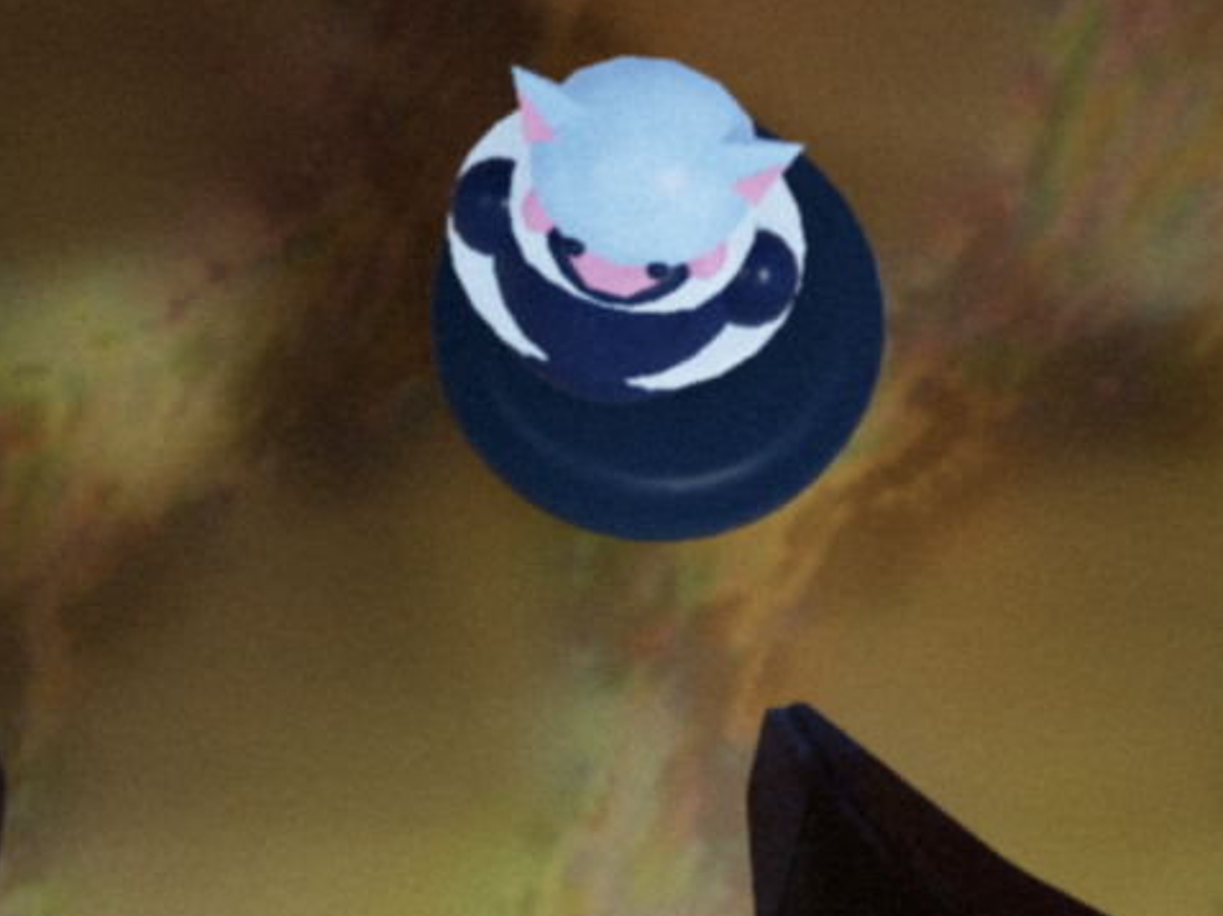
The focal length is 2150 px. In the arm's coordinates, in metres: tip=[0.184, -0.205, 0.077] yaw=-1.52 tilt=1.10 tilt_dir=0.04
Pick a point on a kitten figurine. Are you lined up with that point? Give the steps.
Kitten figurine: at (699, 267)
Spot straight below the gripper: (380, 787)
Offset right in the image ≈ 0.027 m
Offset up in the image ≈ 0.040 m
Image right, in the arm's axes = (cos(yaw), sin(yaw)) = (cos(-1.52), sin(-1.52)) = (0.051, -0.999)
Image up, in the arm's axes = (-sin(yaw), cos(yaw)) = (0.999, 0.051)
Move = offset right × image right + offset up × image up = 0.027 × (0.051, -0.999) + 0.040 × (0.999, 0.051) = (0.041, -0.025) m
Target = tip + move = (0.184, -0.205) + (0.041, -0.025) = (0.225, -0.230) m
Length of the move = √(0.041² + (-0.025)²) = 0.048 m
Lined up (within 0.02 m)? 0.048 ≥ 0.02, so no
